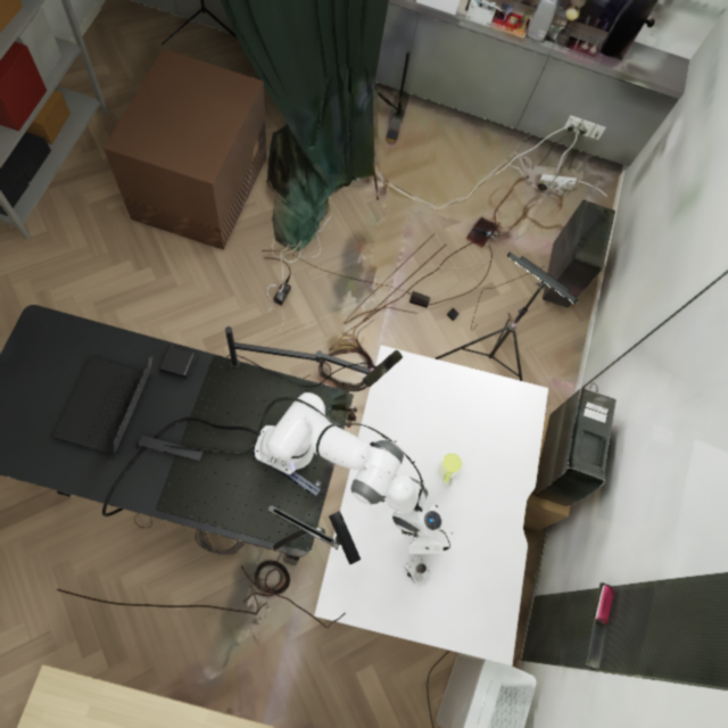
<question>am i right that the brown carton @ 212,184 is further from camera than the small computer @ 171,362
(yes/no)</question>
<answer>yes</answer>
<question>From where this photo was taken, how far away is the laptop @ 118,393? In metres, please. Just the number.</question>
<answer>2.59</answer>
<question>Give me the range from the camera to the point at 241,630. In metres, please. Just the number.</question>
<answer>3.17</answer>
<question>How far from the small computer @ 171,362 is the brown carton @ 212,184? In metres, please. Just the number.</question>
<answer>1.16</answer>
